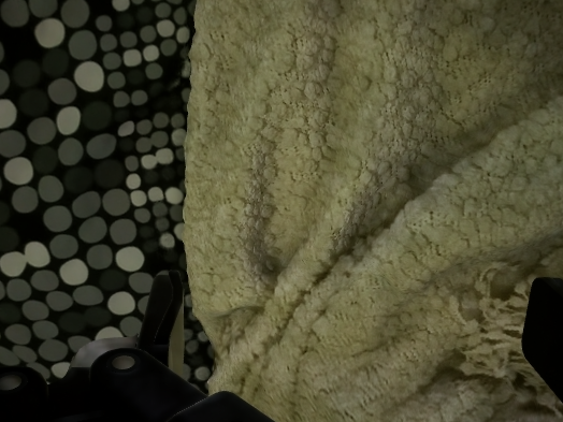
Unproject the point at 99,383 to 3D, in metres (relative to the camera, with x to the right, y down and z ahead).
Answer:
(-0.031, 0.029, 0.105)

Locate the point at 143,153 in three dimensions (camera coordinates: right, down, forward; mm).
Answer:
(-105, -44, 476)

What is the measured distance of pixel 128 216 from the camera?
490 millimetres

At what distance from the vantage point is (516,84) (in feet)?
1.39

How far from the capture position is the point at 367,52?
0.41m

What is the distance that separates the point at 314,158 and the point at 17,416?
1.198 ft

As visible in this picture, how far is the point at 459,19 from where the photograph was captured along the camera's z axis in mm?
412

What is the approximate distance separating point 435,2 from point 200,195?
20.6 centimetres

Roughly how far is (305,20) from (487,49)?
115 mm

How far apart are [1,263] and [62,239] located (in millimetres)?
54

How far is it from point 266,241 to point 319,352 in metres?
0.09

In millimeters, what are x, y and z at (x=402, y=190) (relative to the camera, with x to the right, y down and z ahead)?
(82, -14, 444)

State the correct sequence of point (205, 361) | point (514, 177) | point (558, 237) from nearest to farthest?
point (514, 177) → point (558, 237) → point (205, 361)

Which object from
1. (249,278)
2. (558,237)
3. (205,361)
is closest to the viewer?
(558,237)

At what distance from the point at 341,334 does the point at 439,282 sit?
0.08 m

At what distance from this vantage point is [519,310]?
443 millimetres

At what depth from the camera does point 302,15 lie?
0.40 meters

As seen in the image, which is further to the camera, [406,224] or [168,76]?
[168,76]

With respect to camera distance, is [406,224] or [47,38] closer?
[406,224]

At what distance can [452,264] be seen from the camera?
0.42m

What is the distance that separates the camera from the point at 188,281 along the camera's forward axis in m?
0.50

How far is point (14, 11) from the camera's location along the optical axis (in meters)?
0.45
